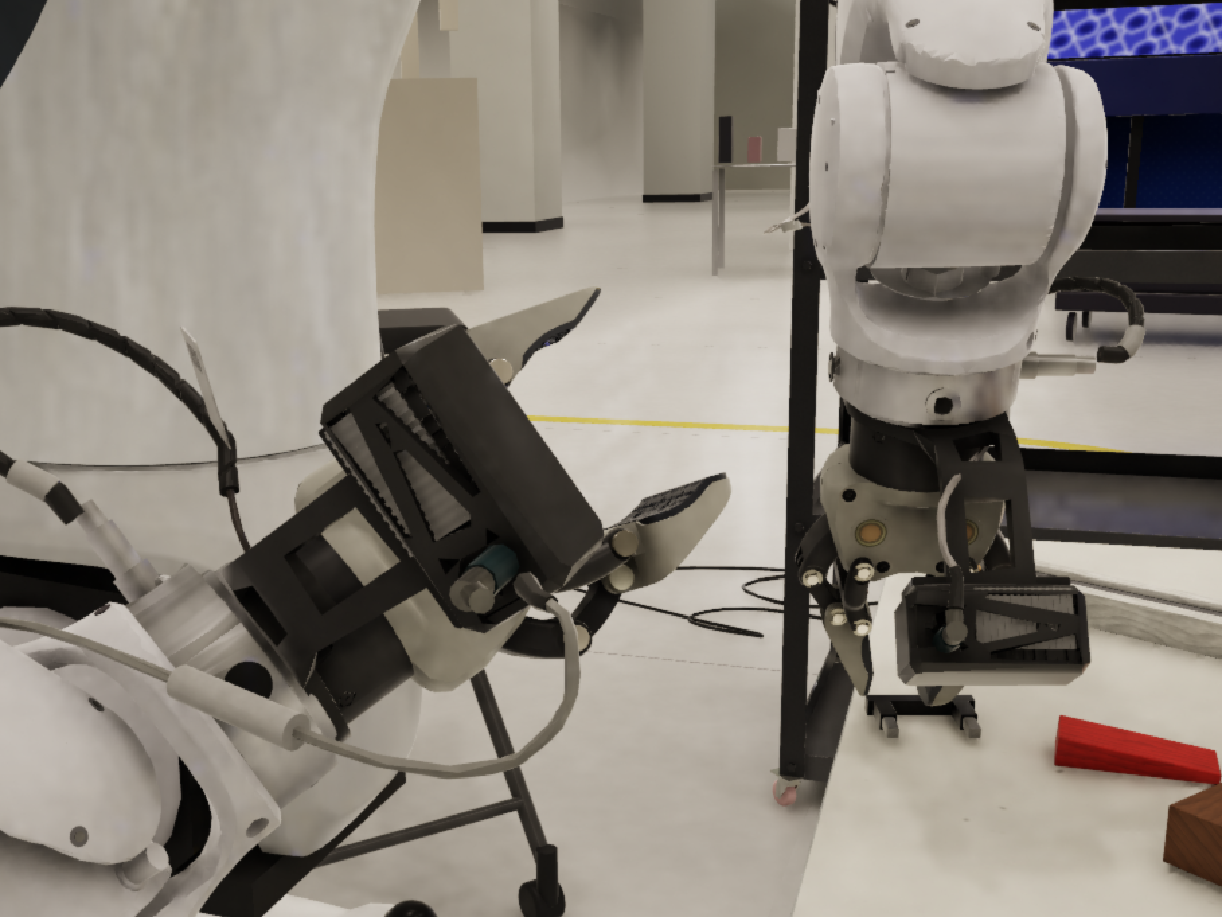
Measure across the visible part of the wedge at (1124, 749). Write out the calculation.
Actual span ~ 7.0 cm
Edge pixels: (1055, 740), (1219, 763)
Span in the image = sqrt((1219 - 1055)**2 + (763 - 740)**2) = 166 px
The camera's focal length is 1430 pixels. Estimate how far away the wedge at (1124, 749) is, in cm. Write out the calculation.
Depth = focal length * actual span / span in the image = 1430 * 7.0 / 166 = 60.3 cm
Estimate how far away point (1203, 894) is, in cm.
53.2
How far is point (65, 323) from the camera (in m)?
0.46
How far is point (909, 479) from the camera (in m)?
0.59
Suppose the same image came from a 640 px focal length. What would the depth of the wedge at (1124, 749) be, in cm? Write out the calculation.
Depth = focal length * actual span / span in the image = 640 * 7.0 / 166 = 27.0 cm
